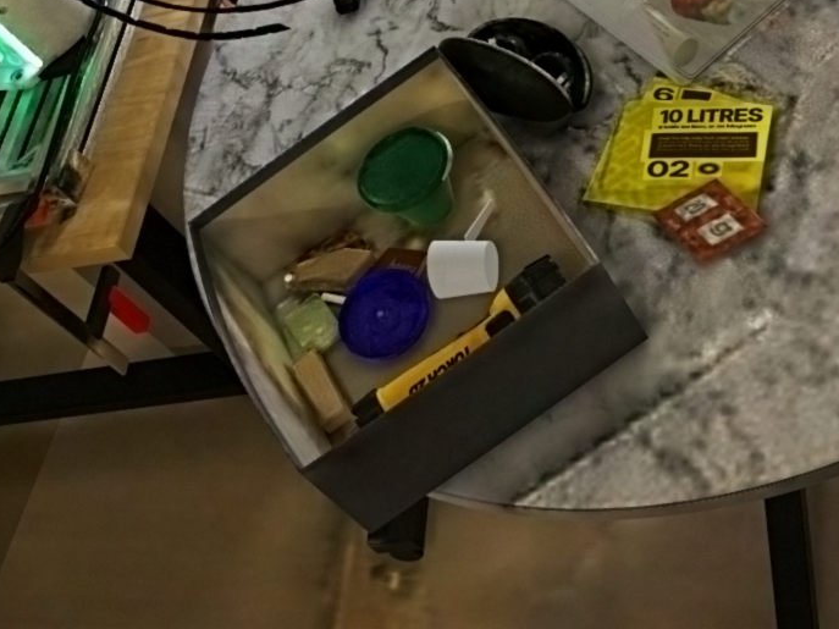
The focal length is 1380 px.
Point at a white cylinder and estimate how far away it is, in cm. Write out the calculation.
Pixel: (464, 260)
Opposite edges: (427, 253), (494, 245)
Size in pixels = sqrt((494 - 427)^2 + (253 - 245)^2) = 67 px
True size: about 5.8 cm
Distance = focal length * true size / size in pixels = 1380 * 5.8 / 67 = 119.5 cm
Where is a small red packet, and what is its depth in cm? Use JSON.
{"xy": [711, 208], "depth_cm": 113.3}
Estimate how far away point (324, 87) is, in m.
1.434
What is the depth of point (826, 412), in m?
0.996
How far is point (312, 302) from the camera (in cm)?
124.1
